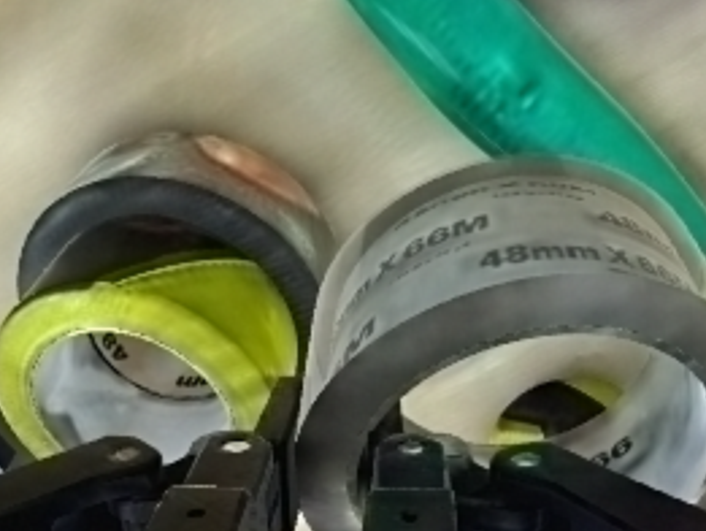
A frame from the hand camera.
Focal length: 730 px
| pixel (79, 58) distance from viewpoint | 28.6 cm. |
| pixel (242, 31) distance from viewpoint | 27.6 cm. |
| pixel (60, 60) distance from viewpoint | 28.7 cm. |
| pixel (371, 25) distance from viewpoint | 24.8 cm. |
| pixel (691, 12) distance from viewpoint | 25.9 cm. |
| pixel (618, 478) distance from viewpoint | 10.2 cm. |
